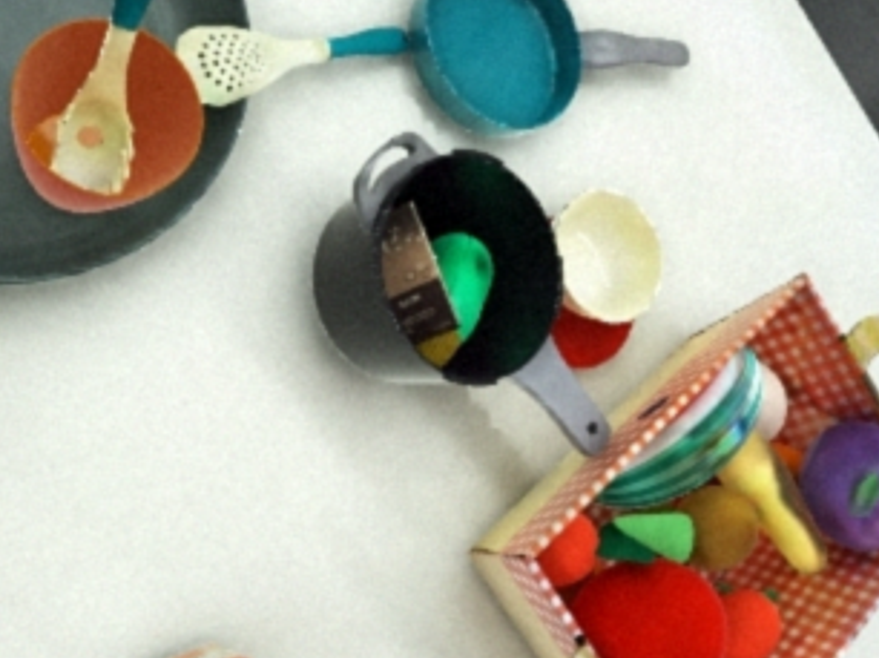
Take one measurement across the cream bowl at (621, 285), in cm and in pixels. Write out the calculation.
True span: about 8.0 cm
Edge pixels: (599, 189), (619, 321)
Span in pixels = sqrt((619 - 599)^2 + (321 - 189)^2) = 134 px
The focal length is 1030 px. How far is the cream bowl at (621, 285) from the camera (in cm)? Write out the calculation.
Distance = focal length * true span / span in pixels = 1030 * 8.0 / 134 = 61.5 cm
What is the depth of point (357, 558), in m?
0.550
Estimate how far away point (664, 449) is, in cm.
54.4
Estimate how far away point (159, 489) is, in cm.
50.4
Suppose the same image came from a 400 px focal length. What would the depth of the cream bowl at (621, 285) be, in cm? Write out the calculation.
Distance = focal length * true span / span in pixels = 400 * 8.0 / 134 = 23.9 cm
